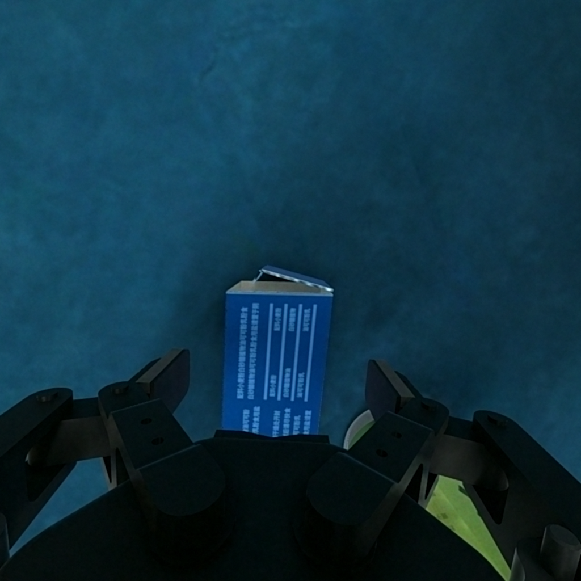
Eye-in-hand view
Distance, the point at x=29, y=497 to the blue cookie box at pixel x=278, y=392? Reply in plain English.

My estimate is 9.4 cm.

Please compare the point at x=29, y=497 and the blue cookie box at pixel x=278, y=392 and say which is nearer to the camera. Reply in plain English.

The point at x=29, y=497, by the look of it.

Distance, the point at x=560, y=543 to the point at x=425, y=454? Reply in plain English.

2.6 cm or so.

In terms of distance from the camera, does the point at x=560, y=543 exceed the point at x=158, y=408?

No.

Is it the case that the point at x=425, y=454 is closer to the camera than the point at x=167, y=366?

Yes.

What is the distance between the camera and the point at x=235, y=487? Reply in plain English.

Somewhere near 6.2 cm.

